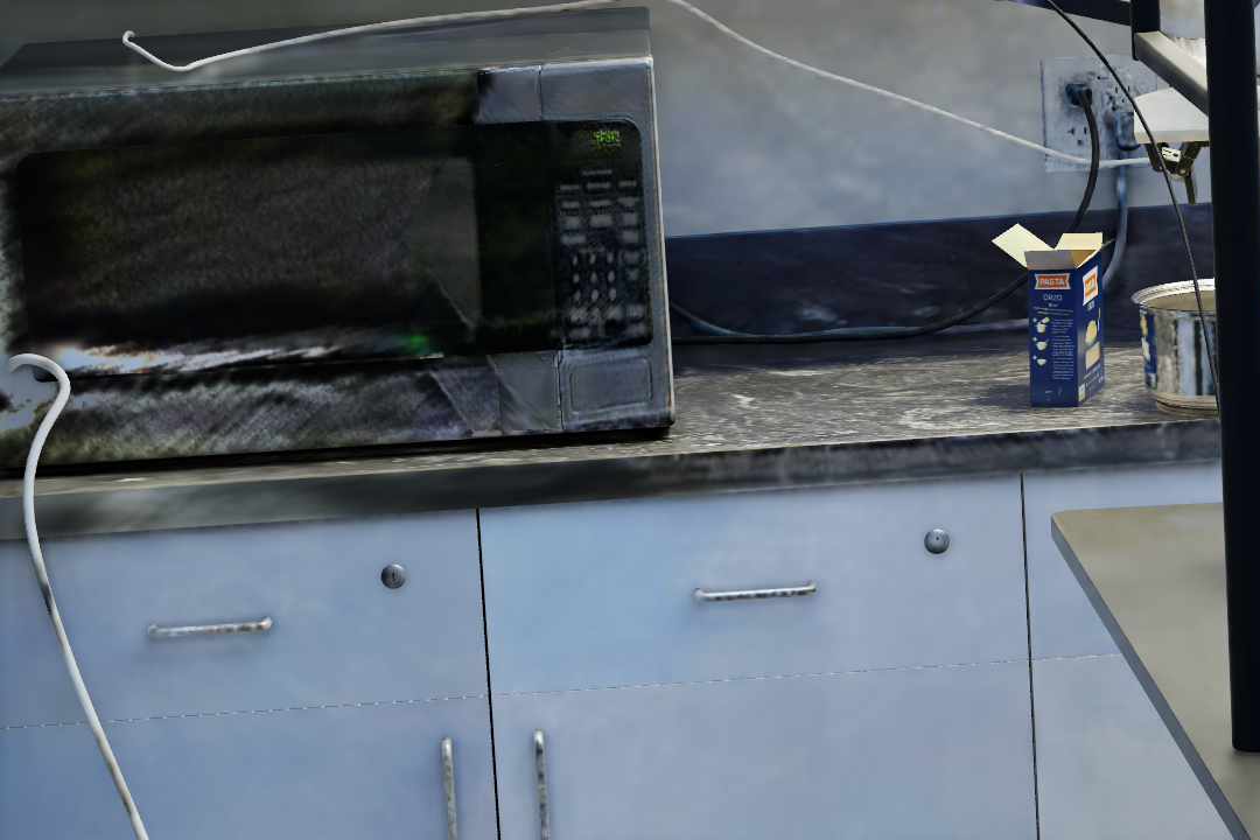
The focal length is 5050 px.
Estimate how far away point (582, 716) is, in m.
4.512
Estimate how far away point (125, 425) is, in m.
4.510
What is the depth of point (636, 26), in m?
4.741
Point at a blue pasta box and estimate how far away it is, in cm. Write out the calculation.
Location: (1079, 285)
Edge pixels: (1040, 406), (1053, 248)
Size in the image = √((1053 − 1040)² + (406 − 248)²) = 159 px
Real size ≈ 15.0 cm
Distance from the camera = focal length × real size ÷ size in the image = 5050 × 15.0 ÷ 159 = 476.4 cm
